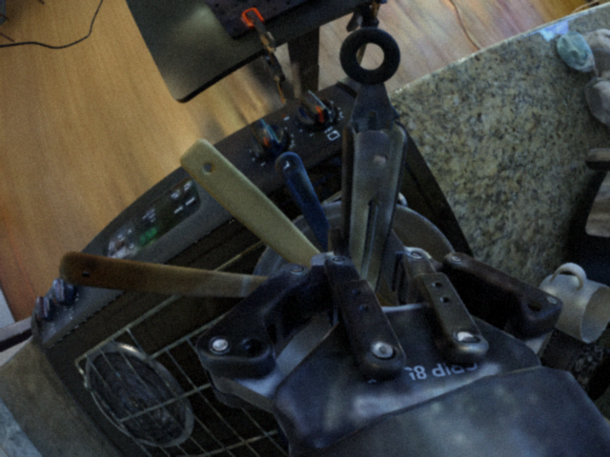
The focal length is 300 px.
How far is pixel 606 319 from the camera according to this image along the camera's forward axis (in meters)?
0.274

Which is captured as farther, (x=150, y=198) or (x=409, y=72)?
(x=409, y=72)

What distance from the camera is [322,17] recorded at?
419mm

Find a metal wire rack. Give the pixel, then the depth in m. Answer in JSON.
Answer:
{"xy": [127, 328], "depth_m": 0.379}

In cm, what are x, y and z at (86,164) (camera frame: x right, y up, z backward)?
(-116.2, 34.2, -127.1)

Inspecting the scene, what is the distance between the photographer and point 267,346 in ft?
0.264

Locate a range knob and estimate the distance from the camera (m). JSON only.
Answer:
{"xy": [42, 314], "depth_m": 0.399}

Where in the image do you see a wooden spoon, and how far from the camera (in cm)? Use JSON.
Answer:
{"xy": [215, 182], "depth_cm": 18.8}

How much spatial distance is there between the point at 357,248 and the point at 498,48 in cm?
48.9

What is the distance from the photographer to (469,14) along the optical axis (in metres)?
1.164

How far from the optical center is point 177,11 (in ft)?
1.384

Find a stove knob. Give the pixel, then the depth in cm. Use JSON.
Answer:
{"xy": [310, 113], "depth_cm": 37.2}

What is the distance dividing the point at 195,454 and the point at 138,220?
17.16 inches

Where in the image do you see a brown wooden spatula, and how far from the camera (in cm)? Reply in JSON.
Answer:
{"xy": [130, 281], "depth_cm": 16.5}

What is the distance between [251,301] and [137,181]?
1427 mm

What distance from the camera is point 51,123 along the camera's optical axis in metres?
1.262

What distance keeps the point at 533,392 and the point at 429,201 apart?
0.371 meters

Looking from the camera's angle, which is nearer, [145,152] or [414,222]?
[414,222]

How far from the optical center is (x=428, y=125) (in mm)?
383

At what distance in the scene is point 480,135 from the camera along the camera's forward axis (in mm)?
381

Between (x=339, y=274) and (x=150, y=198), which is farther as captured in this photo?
(x=150, y=198)

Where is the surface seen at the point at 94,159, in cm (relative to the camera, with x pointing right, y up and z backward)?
(-109.7, 36.1, -126.8)
